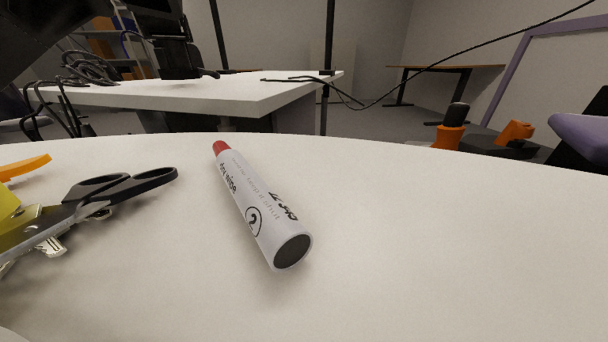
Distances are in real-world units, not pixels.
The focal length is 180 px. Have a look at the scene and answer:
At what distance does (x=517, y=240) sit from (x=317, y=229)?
3.56 inches

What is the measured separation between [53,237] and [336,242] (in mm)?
128

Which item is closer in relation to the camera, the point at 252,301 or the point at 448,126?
the point at 252,301

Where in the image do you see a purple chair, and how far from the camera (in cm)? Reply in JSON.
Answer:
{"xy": [586, 133], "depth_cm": 62.4}

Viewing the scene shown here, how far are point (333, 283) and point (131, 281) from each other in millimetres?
76

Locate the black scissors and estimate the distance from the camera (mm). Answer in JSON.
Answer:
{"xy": [64, 216], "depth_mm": 68}

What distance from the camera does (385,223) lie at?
0.090 m

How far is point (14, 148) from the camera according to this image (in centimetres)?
18.3

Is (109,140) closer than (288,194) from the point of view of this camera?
No

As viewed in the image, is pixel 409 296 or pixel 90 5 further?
pixel 90 5

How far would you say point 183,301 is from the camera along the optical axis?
61 mm

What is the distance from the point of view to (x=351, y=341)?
5.2cm

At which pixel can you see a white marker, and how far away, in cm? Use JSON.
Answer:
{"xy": [250, 197], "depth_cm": 8.2}

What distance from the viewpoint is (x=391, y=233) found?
8.5cm

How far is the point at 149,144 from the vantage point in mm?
188

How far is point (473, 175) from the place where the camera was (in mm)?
128

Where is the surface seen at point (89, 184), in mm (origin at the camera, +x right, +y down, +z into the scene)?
(-136, 8, 113)

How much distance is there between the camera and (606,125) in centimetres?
67.9

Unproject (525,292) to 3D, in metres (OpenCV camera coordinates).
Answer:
(0.078, 0.043, 0.062)

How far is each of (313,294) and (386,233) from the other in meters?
0.045
